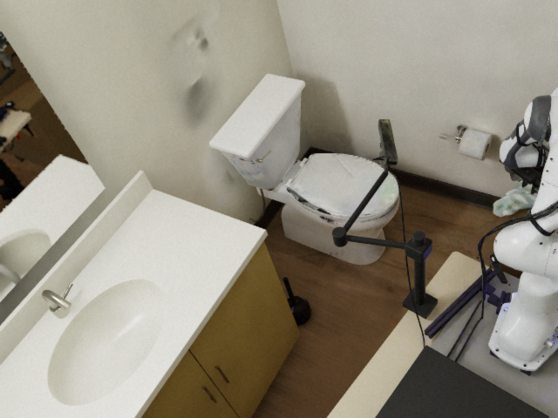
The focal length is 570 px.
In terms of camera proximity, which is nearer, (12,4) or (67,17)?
(12,4)

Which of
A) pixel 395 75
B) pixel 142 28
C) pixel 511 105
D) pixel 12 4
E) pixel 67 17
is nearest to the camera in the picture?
pixel 12 4

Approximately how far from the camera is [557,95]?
4.525ft

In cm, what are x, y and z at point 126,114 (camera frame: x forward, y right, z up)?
(200.3, -53.8, 33.4)

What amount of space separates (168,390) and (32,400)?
0.408 meters

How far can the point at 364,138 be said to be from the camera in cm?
297.3

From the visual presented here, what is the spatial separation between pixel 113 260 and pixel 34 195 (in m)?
0.377

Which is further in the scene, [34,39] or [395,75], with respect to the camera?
[395,75]

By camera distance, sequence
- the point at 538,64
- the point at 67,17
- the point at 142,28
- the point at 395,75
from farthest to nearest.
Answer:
the point at 395,75, the point at 538,64, the point at 142,28, the point at 67,17

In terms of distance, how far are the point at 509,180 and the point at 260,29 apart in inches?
53.18

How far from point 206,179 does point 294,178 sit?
417 millimetres

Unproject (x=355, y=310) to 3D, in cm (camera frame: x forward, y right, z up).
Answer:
(266.0, 35.8, -47.7)

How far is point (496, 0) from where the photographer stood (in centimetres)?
203.2

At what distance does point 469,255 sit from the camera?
8.927 ft

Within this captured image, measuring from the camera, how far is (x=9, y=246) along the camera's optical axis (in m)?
1.740

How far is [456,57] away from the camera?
2.303 m

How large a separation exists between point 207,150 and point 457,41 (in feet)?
3.659

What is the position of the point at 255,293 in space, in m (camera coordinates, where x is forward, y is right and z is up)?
(2.052, -0.087, -0.305)

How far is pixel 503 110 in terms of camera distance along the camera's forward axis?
2374 millimetres

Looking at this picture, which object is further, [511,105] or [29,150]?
[511,105]

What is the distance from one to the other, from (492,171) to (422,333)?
1263 millimetres

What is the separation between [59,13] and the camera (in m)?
1.665

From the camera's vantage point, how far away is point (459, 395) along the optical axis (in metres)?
1.498
